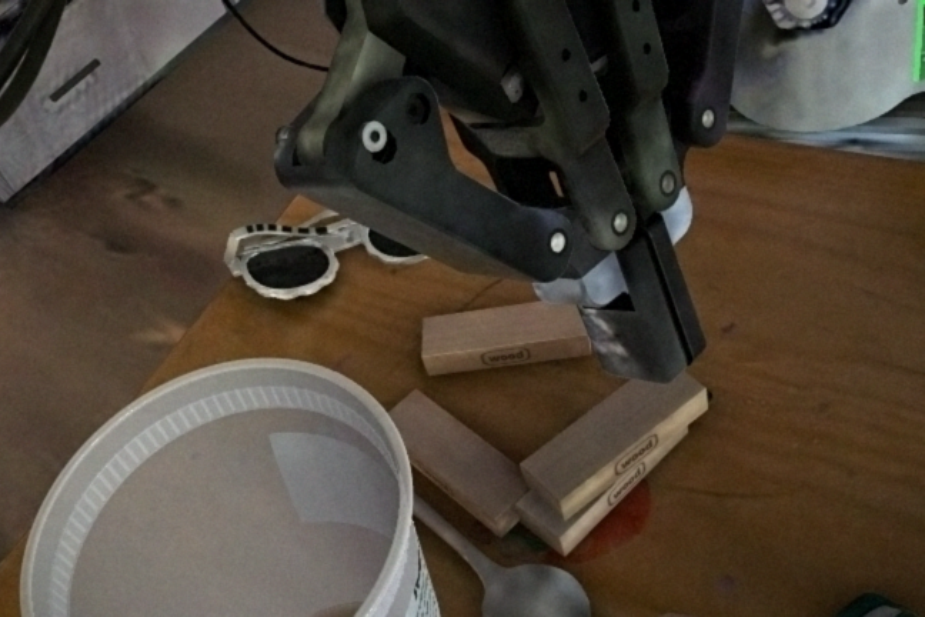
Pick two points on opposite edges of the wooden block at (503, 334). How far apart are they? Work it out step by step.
True size ≈ 2.7 cm
Endpoints: (500, 307), (508, 365)
Size in pixels = √((508 − 500)² + (365 − 307)²) = 59 px
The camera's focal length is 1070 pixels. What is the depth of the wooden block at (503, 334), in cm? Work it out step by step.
Depth = focal length × true size / size in pixels = 1070 × 2.7 / 59 = 49.0 cm
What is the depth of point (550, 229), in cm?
21.3
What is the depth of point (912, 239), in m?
0.476
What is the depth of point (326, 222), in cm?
59.2
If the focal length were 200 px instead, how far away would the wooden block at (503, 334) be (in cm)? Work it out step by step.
Depth = focal length × true size / size in pixels = 200 × 2.7 / 59 = 9.2 cm
